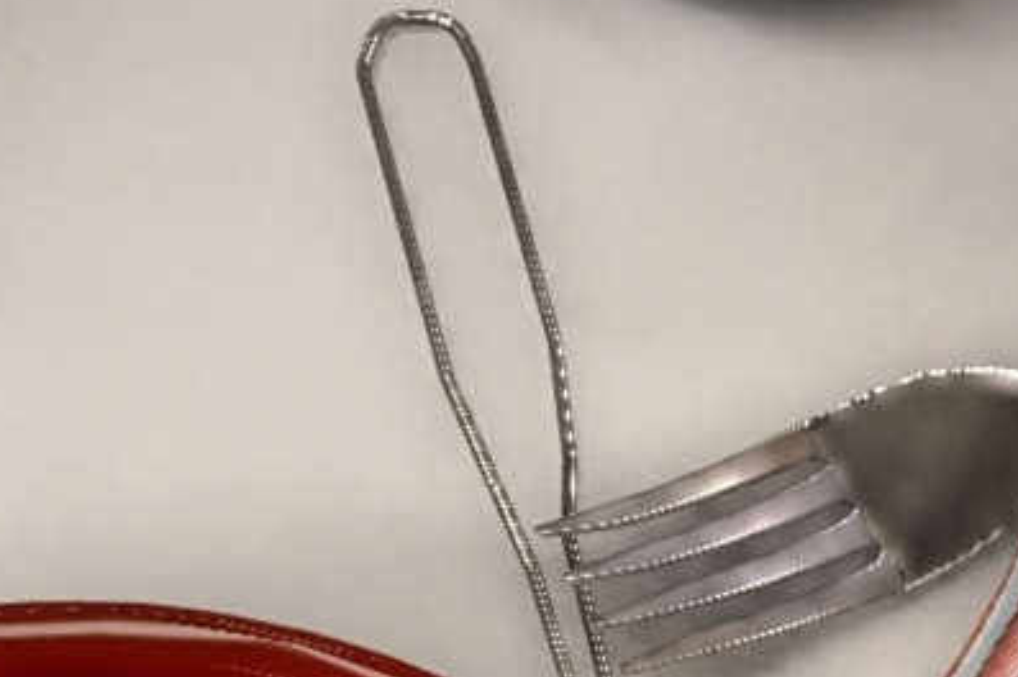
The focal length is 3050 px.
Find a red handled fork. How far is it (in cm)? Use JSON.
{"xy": [970, 452], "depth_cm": 36.2}
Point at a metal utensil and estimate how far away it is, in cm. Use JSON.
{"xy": [470, 50], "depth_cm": 37.6}
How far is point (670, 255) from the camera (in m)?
0.373
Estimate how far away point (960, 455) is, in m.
0.362
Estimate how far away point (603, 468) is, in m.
0.364
